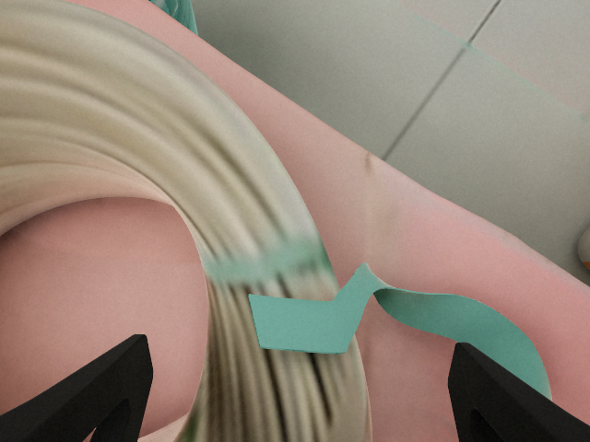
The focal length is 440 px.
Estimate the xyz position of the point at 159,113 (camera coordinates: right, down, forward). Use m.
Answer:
(-0.032, -0.025, 0.102)

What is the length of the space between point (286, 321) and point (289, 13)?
0.483 metres

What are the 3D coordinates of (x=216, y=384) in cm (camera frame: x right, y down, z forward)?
(-1.9, 3.9, 10.5)

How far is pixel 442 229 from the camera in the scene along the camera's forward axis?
166mm

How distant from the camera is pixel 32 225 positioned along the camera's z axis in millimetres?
167

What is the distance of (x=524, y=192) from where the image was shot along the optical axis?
0.473 m

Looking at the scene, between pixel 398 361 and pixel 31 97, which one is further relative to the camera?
pixel 398 361

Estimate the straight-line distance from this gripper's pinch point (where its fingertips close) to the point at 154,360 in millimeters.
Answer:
76

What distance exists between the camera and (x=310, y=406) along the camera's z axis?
92 millimetres

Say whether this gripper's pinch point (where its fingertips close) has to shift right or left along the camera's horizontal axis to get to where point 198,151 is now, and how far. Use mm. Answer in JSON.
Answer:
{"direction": "left", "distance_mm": 24}

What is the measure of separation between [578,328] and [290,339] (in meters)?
0.130

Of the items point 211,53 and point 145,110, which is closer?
point 145,110

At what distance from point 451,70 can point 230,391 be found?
0.480 meters

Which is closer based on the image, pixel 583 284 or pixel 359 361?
pixel 359 361

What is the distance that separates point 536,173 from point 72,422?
20.00 inches

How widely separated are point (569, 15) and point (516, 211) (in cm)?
23.7

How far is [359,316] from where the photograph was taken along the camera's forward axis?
101mm

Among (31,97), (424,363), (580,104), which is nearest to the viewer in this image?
(31,97)

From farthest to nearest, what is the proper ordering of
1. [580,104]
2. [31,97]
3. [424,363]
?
[580,104] → [424,363] → [31,97]

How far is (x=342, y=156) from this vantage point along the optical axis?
0.558 ft

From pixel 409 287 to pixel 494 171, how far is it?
366 mm

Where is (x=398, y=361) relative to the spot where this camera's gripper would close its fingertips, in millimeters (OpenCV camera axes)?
(37, 17, 51)

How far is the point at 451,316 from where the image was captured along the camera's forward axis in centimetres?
13.2

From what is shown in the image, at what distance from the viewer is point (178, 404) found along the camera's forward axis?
15.8 cm

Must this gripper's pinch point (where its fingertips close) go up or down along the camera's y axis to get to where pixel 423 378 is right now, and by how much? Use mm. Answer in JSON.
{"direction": "down", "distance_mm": 23}

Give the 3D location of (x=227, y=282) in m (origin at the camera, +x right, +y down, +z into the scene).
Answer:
(-0.016, 0.015, 0.105)

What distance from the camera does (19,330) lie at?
16.2 centimetres
